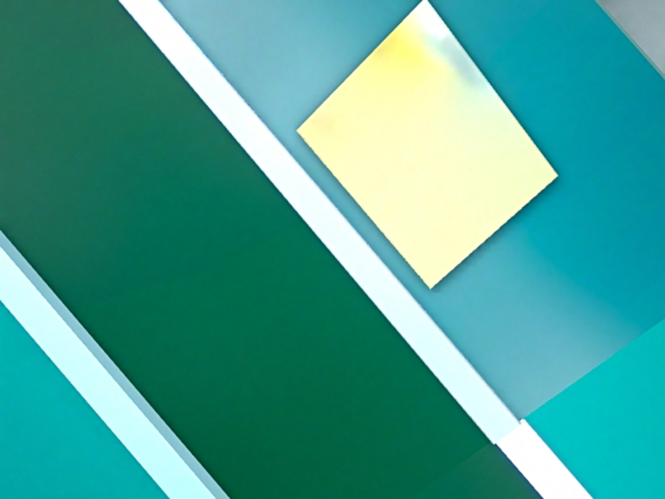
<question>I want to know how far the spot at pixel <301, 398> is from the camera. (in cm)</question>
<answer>71.4</answer>
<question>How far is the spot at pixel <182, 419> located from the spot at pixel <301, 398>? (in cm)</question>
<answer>19.4</answer>
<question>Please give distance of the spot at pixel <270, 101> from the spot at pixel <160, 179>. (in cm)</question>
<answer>19.7</answer>
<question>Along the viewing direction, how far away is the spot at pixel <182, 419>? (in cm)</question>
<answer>74.8</answer>
